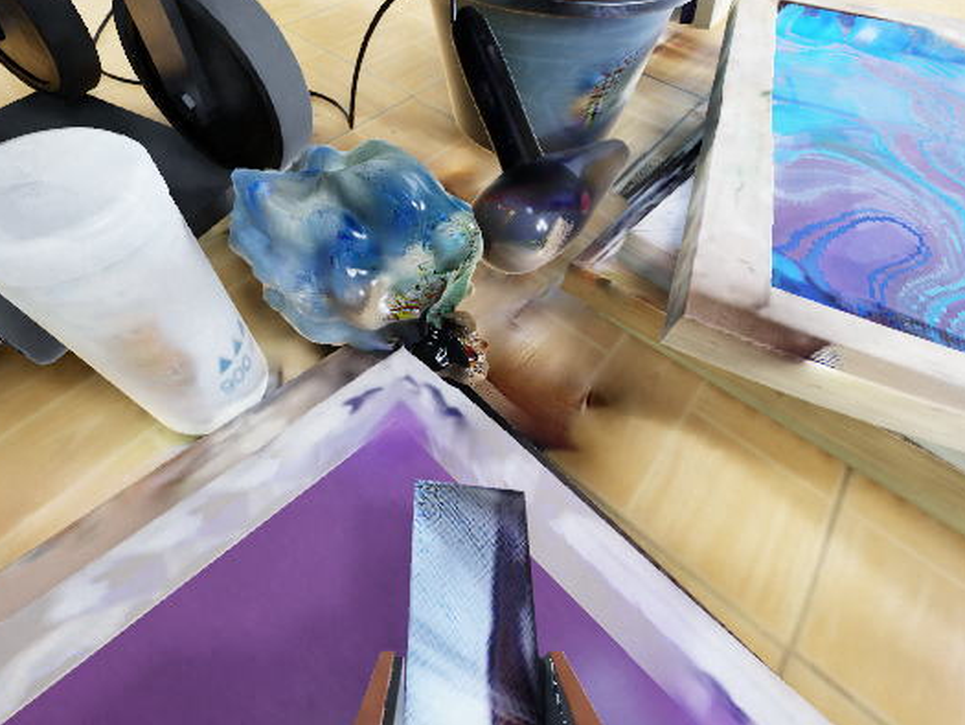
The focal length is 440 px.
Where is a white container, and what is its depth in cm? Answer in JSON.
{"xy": [201, 348], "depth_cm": 26.9}
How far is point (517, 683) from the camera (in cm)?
13.5
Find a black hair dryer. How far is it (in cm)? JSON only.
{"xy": [517, 243], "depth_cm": 37.6}
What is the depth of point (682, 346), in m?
0.27
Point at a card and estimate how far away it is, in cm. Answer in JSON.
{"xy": [453, 611], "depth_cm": 14.6}
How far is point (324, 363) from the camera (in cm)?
35.3
